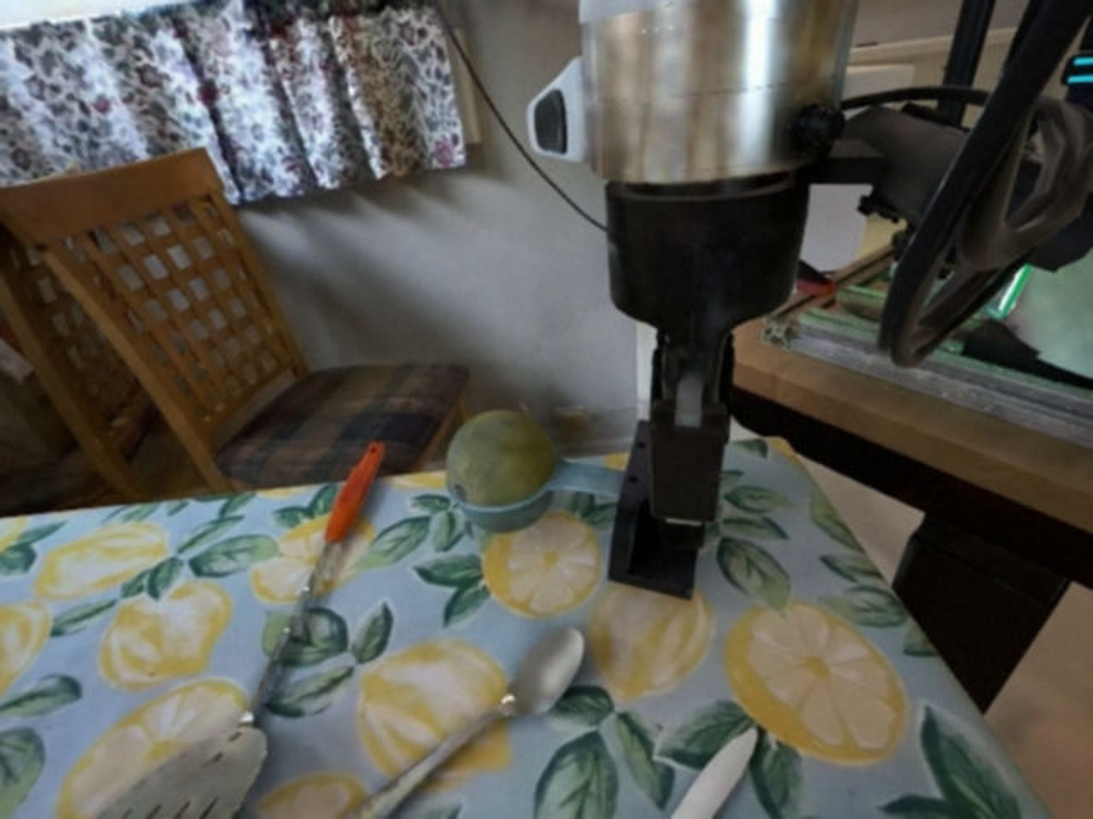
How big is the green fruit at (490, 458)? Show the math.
True size ≈ 6.4 cm
Edges: (446, 458), (556, 458)
Size in pixels = 556 - 446 = 110 px
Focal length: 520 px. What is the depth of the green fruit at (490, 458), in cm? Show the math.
Distance from the camera = focal length × true size / size in pixels = 520 × 6.4 / 110 = 30.3 cm
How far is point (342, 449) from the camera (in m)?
0.970
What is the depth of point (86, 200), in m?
0.893
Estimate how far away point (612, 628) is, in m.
0.279
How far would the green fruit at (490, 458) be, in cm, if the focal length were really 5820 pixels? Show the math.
Distance from the camera = focal length × true size / size in pixels = 5820 × 6.4 / 110 = 338.6 cm
